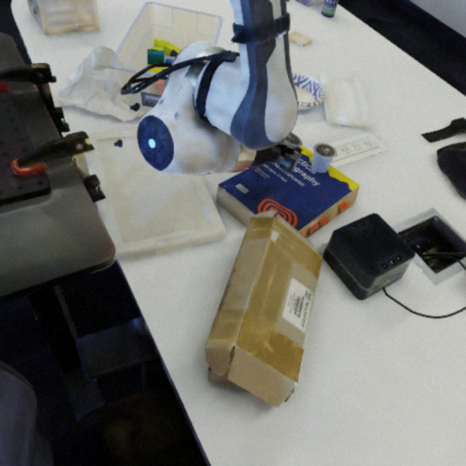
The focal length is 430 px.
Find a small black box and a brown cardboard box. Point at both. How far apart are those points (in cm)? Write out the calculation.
Small black box: at (358, 258), depth ≈ 75.4 cm
Brown cardboard box: at (271, 359), depth ≈ 59.2 cm
Gap across the image ≈ 19.2 cm
Depth gap = 75.4 − 59.2 = 16.2 cm
Straight-line distance = √(gap across the image² + depth gap²) = √(19.2² + 16.2²) = 25.1 cm
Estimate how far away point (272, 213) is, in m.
0.74
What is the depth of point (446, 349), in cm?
75.4
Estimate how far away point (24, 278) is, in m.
0.53
